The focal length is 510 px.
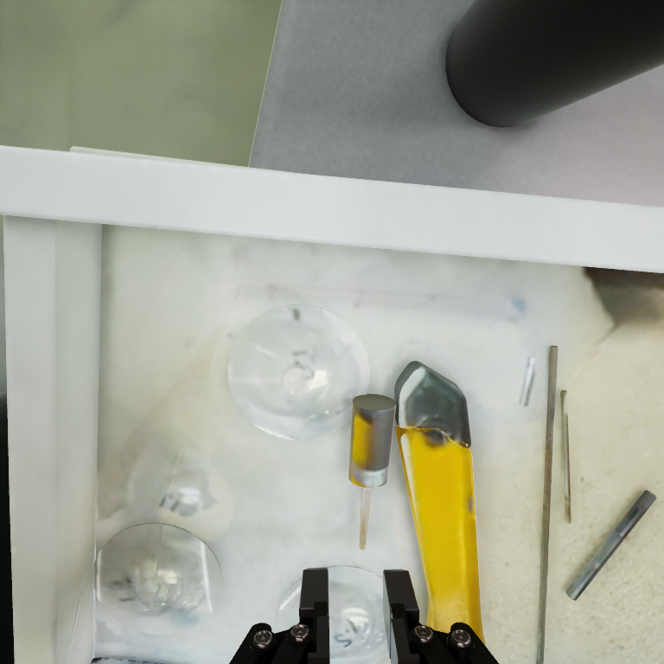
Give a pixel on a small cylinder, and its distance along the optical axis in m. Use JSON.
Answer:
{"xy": [373, 409], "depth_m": 0.169}

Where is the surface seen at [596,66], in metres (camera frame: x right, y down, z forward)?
(0.166, -0.167, 0.320)

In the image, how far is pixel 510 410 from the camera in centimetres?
18.6

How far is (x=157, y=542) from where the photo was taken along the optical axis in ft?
0.629

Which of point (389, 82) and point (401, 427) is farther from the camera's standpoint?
point (389, 82)

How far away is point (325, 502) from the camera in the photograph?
193mm

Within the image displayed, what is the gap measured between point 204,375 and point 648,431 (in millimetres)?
164

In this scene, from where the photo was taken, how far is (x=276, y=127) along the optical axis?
0.535m

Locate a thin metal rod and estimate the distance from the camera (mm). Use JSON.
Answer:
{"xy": [544, 581], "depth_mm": 200}

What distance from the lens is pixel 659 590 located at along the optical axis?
0.671 ft

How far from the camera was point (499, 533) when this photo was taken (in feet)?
0.648

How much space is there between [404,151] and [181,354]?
0.435 m

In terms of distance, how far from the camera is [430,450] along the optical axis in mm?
178

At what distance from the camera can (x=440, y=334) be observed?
0.586 feet

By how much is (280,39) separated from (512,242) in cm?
48.4

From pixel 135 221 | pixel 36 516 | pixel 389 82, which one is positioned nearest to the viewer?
pixel 135 221

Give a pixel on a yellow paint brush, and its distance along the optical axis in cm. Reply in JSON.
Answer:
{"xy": [433, 432], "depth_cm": 17.7}

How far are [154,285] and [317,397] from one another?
0.221ft

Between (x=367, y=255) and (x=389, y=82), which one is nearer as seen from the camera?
(x=367, y=255)

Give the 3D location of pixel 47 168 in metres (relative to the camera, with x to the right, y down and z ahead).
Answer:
(-0.071, -0.041, 0.128)

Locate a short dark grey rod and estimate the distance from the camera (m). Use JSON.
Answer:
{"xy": [631, 519], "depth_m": 0.192}
